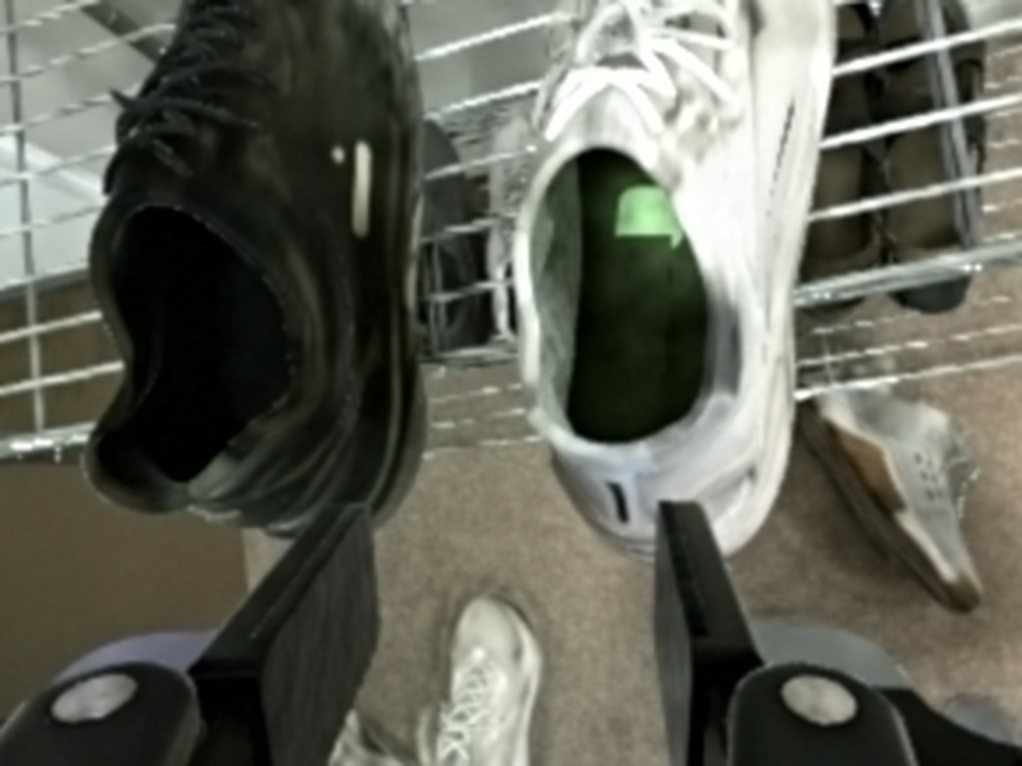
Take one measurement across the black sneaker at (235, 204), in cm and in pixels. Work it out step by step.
Real size ≈ 12.4 cm
Opposite edges: (105, 200), (422, 210)
Apparent size = √((422 − 105)² + (210 − 200)²) = 317 px
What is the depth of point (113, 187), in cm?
24.1
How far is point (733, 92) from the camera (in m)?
0.22
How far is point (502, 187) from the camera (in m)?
0.74
